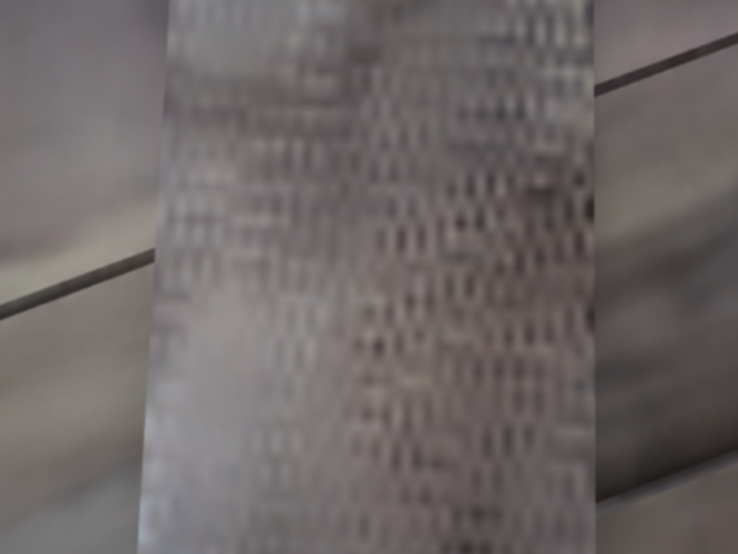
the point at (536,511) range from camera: 3.6 in.
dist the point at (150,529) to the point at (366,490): 0.8 in.
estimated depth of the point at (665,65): 6.0 in.
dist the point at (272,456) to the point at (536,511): 0.9 in.
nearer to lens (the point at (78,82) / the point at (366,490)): The point at (366,490).
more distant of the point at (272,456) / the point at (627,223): The point at (627,223).
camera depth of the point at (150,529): 3.7 in.
